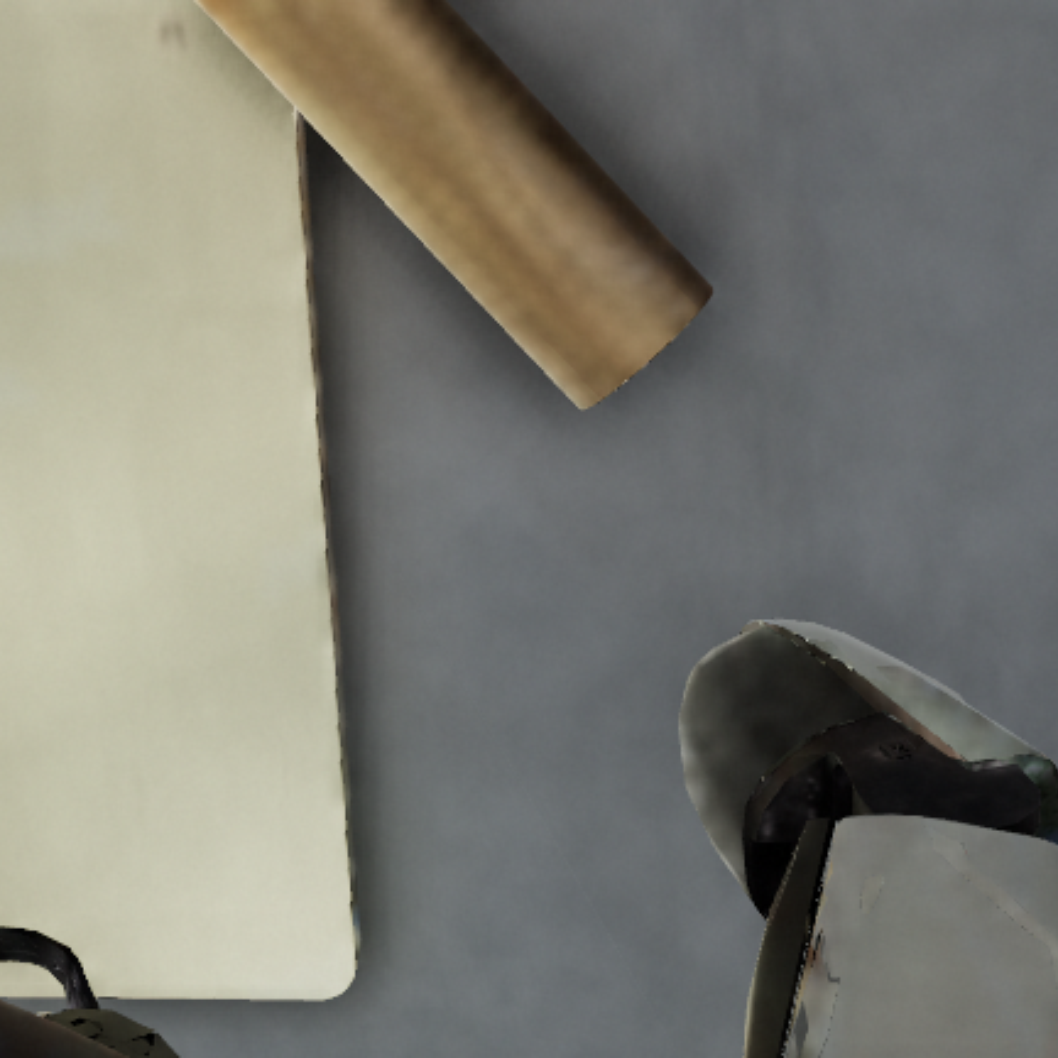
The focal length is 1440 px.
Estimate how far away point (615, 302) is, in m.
0.201
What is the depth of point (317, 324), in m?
0.241
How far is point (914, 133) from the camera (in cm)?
22.3
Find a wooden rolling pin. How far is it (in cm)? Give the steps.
Location: (598, 253)
Endpoints: (392, 210), (524, 85)
Apparent size = sqrt((524 - 392)^2 + (210 - 85)^2) = 182 px
True size ≈ 2.5 cm
Distance = focal length * true size / apparent size = 1440 * 2.5 / 182 = 19.8 cm
